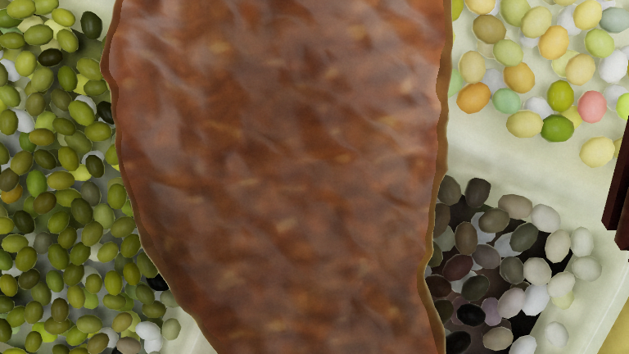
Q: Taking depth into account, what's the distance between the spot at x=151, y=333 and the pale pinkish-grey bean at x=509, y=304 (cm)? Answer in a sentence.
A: The spot at x=151, y=333 and the pale pinkish-grey bean at x=509, y=304 sit about 7.6 cm from each other.
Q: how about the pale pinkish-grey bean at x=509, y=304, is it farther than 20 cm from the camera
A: Nope
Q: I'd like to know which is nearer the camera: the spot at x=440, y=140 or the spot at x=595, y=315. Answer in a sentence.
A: Between the spot at x=440, y=140 and the spot at x=595, y=315, the one more in the foreground is the spot at x=440, y=140.
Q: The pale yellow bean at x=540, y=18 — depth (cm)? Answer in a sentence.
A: The camera sees the pale yellow bean at x=540, y=18 at a depth of 14.7 cm.
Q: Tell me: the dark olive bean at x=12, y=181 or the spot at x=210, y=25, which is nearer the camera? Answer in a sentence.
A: Measured from the camera, the closer of the dark olive bean at x=12, y=181 and the spot at x=210, y=25 is the spot at x=210, y=25.
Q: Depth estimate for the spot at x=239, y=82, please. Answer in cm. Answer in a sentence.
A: The depth at the spot at x=239, y=82 is 12.8 cm.
